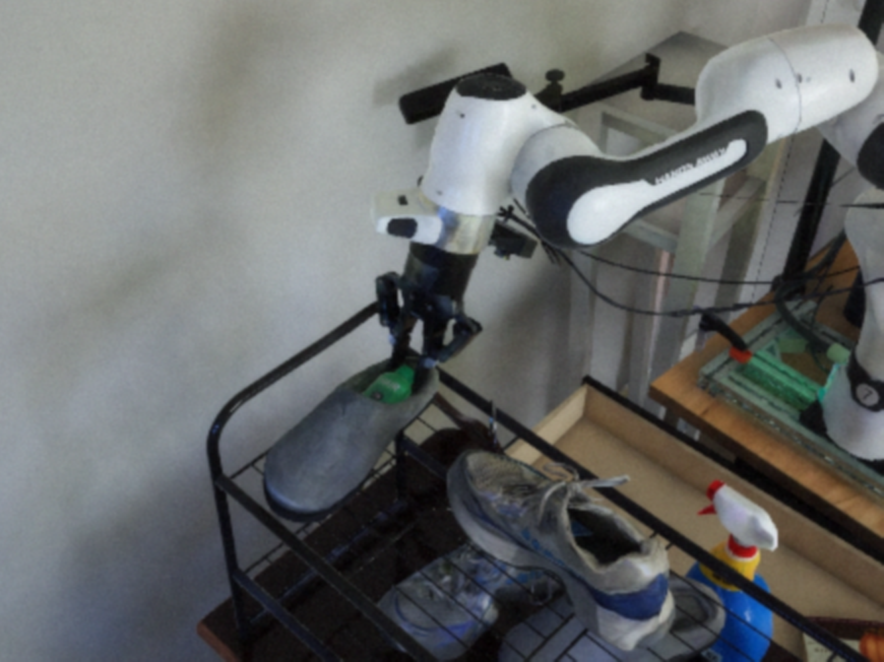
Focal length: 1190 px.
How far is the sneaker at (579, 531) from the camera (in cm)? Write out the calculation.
Physical size ≈ 25.8 cm
Edges: (469, 449), (675, 603)
Size in the image = sqrt((675 - 469)^2 + (603 - 449)^2) = 257 px
Distance from the camera = focal length * physical size / size in the image = 1190 * 25.8 / 257 = 119.5 cm
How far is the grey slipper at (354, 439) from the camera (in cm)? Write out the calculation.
Physical size ≈ 9.0 cm
Edges: (320, 401), (375, 463)
Size in the image = sqrt((375 - 320)^2 + (463 - 401)^2) = 83 px
Distance from the camera = focal length * physical size / size in the image = 1190 * 9.0 / 83 = 129.0 cm
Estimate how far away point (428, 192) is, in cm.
123.2
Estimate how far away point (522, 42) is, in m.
1.865
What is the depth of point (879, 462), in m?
1.731
